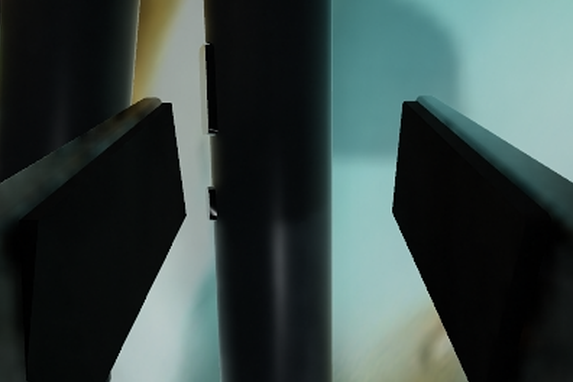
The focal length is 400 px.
How far should I advance the hand so its fingertips are level with the black microphone near (246, 57)? In millimetres, please. Reply in plain English.

Moving straight along its axis, the tool tip reaches the level of the black microphone near (246, 57) after 11 mm.

How far from the tips of my gripper is the spot at pixel (330, 48)? In millimetres, please. Reply in plain English.

The distance from the fingertips to the spot at pixel (330, 48) is 34 mm.

Does the hand have to go higher or lower in its camera image to point at the black microphone near (246, 57)? Reply in plain English.

Seen from the hand camera, aiming at the black microphone near (246, 57) calls for a shift up.

The black microphone near (246, 57): left or right of the hand? Reply in plain English.

With respect to the fingers, the black microphone near (246, 57) is located on the left.

